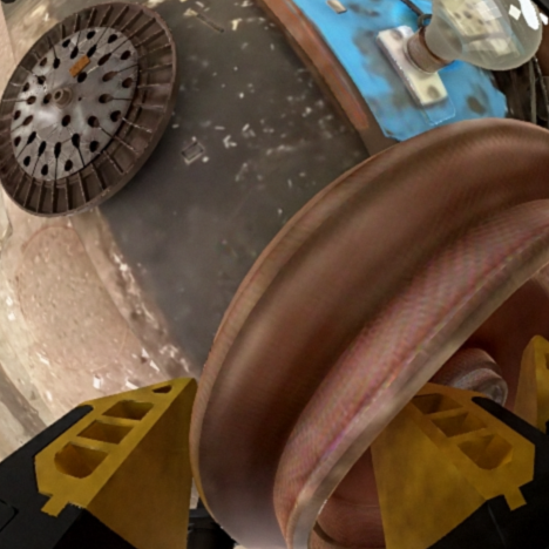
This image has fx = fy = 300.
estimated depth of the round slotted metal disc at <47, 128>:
164 mm
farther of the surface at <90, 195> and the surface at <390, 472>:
the surface at <90, 195>
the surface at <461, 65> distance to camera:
147 mm
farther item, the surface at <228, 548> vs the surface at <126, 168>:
the surface at <228, 548>
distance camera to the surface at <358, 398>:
39 mm
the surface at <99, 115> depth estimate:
164 mm
